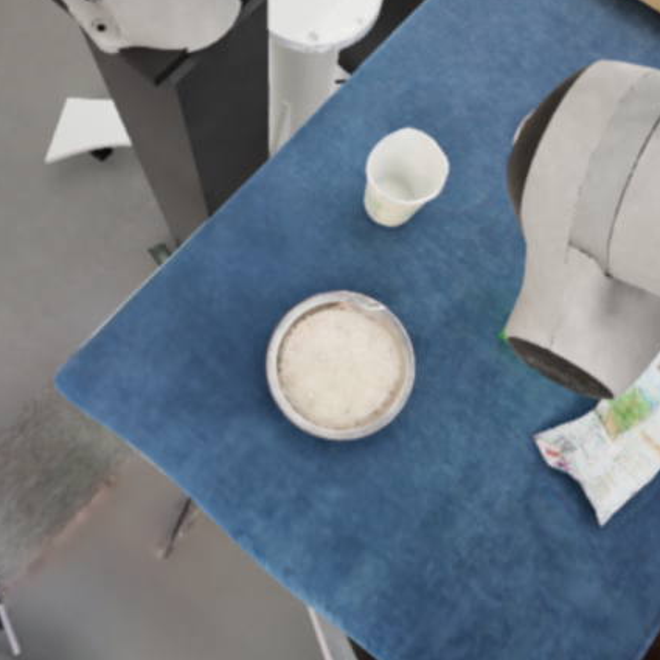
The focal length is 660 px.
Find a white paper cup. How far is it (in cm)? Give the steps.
Location: (390, 182)
Endpoints: (365, 203), (437, 144)
Size in the image = sqrt((437 - 365)**2 + (203 - 144)**2) = 93 px
Physical size ~ 9.3 cm
Distance from the camera = focal length * physical size / size in the image = 660 * 9.3 / 93 = 66.0 cm
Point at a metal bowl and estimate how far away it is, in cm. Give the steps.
Location: (356, 328)
Endpoints: (340, 290), (340, 440)
Size in the image = 440 - 290 = 150 px
Physical size ~ 13.5 cm
Distance from the camera = focal length * physical size / size in the image = 660 * 13.5 / 150 = 59.4 cm
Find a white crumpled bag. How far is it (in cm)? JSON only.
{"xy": [643, 413], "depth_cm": 65.5}
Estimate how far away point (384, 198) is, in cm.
58.5
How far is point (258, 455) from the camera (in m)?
0.607
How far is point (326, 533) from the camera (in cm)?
60.6
